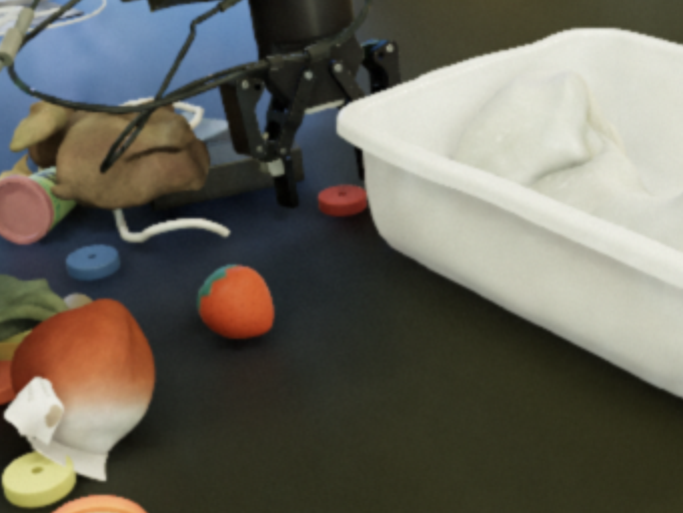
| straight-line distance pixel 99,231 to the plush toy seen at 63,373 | 298 mm |
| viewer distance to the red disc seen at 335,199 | 936 mm |
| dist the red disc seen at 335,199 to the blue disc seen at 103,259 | 181 mm |
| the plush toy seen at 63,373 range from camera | 659 mm |
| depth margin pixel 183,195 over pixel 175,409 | 251 mm |
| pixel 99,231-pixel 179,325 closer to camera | pixel 179,325 |
